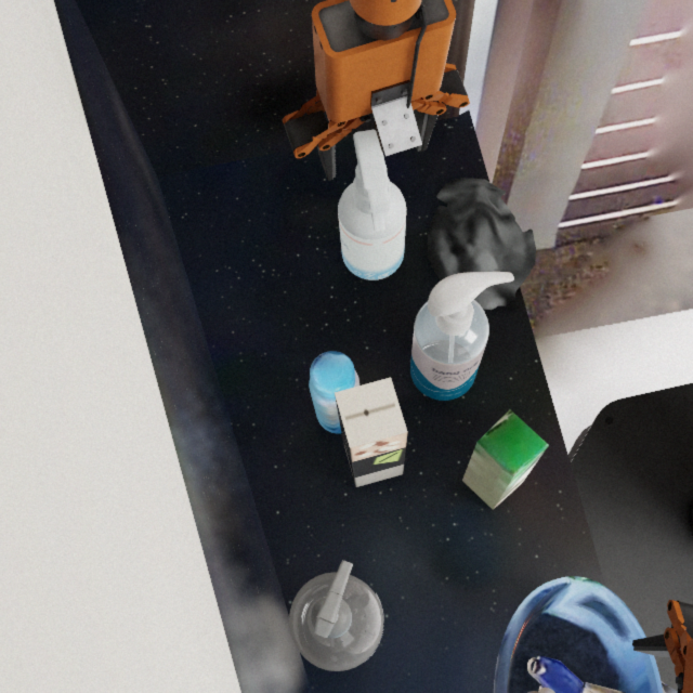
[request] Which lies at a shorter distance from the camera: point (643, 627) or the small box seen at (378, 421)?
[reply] The small box seen at (378, 421)
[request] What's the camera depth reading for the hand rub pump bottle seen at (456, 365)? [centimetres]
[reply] About 71.9cm
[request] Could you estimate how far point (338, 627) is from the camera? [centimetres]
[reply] About 63.1cm
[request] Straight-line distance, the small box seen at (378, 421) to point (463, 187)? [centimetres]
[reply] About 34.3cm
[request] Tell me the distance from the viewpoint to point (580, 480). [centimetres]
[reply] About 129.3cm
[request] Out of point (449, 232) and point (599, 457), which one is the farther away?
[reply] Point (599, 457)
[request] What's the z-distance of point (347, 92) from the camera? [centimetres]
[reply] About 54.1cm
